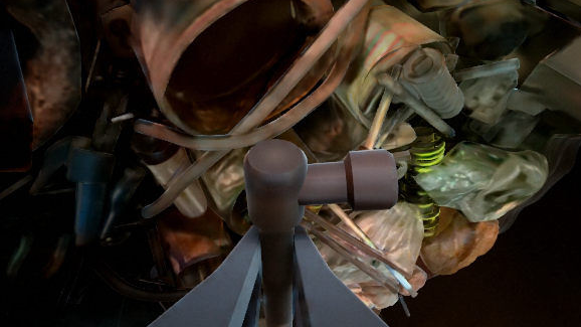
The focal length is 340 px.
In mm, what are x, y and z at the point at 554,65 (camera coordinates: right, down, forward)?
(268, -99, 343)

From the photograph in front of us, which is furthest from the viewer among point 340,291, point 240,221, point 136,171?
point 240,221

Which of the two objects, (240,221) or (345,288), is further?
(240,221)

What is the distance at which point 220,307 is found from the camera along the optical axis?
6.5 centimetres

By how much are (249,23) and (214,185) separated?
199mm

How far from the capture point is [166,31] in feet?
1.01

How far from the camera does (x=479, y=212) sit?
0.48 metres

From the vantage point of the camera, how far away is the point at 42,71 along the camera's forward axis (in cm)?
30.2

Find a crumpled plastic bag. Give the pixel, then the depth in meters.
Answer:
(476,191), 0.454 meters

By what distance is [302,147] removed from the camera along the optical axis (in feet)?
1.48

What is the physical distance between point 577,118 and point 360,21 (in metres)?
0.26

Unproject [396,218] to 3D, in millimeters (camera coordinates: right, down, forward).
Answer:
(162, 84, 521)

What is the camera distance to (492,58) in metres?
0.41

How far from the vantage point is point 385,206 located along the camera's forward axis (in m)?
0.09

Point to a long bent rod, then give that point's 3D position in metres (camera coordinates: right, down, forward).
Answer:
(303,62), at (0.013, -0.100, 0.341)

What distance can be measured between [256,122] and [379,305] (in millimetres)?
373

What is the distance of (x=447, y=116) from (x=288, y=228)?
0.41 metres

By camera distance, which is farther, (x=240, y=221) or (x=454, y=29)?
(x=240, y=221)

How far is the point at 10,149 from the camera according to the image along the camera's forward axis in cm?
21.7
